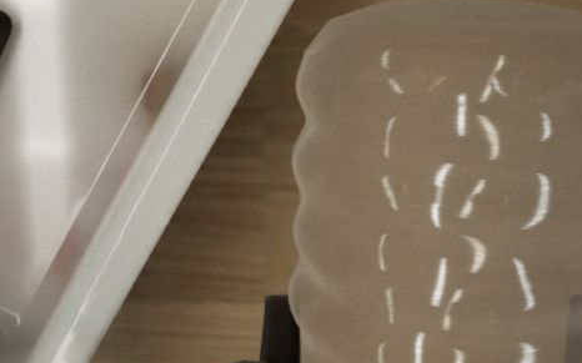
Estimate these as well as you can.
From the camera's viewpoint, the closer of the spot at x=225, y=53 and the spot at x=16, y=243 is the spot at x=225, y=53.
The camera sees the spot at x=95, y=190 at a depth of 30.7 centimeters.
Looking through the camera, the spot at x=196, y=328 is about 32.8 centimeters away.
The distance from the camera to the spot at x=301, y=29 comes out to 28.8 centimeters.
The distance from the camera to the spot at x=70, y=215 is 31.1 centimeters.
